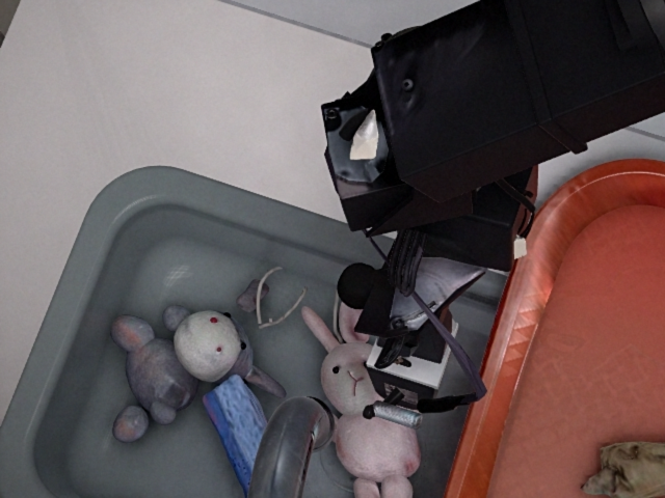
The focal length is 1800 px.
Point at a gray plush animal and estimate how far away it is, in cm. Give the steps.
Location: (156, 388)
Edge pixels: (125, 374), (251, 345)
Size in the image = √((251 − 125)² + (374 − 345)²) = 129 px
Real size ≈ 6.5 cm
Depth = focal length × real size ÷ size in the image = 1800 × 6.5 ÷ 129 = 90.7 cm
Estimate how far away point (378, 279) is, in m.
0.672
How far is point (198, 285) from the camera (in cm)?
90.8
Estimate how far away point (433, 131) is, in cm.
56.0
